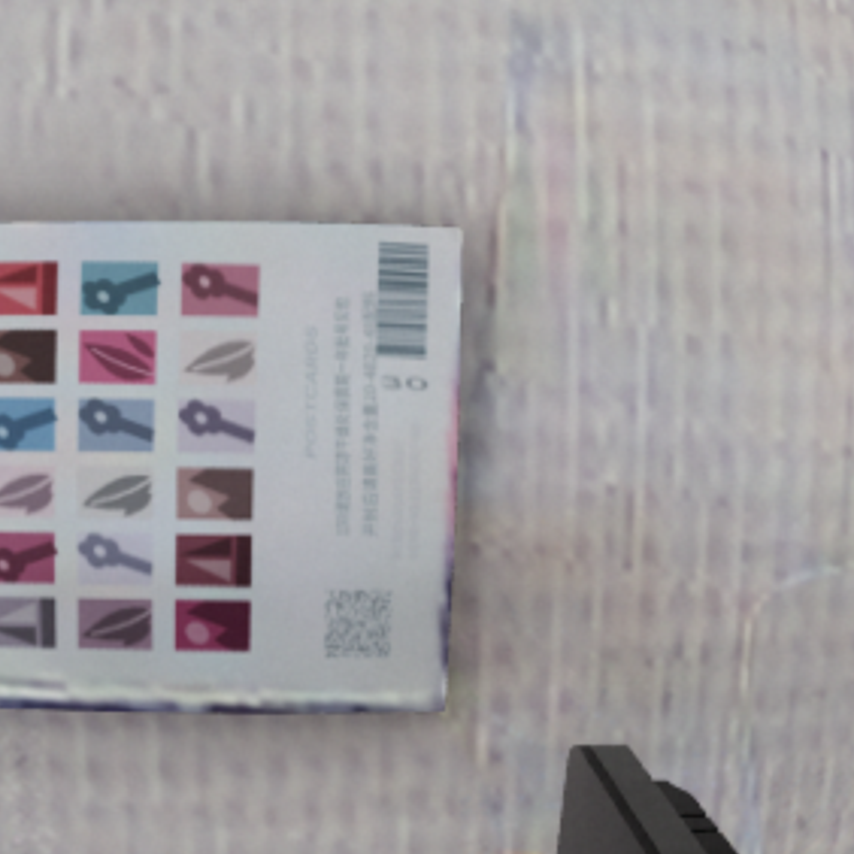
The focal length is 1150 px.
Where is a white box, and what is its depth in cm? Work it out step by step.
Pixel: (292, 534)
Edges: (56, 221), (56, 710)
Apparent size = 710 - 221 = 489 px
Real size ≈ 9.7 cm
Depth = focal length · real size / apparent size = 1150 · 9.7 / 489 = 22.8 cm
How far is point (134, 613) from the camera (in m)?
0.23
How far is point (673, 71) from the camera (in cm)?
23.4
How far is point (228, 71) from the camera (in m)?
0.23
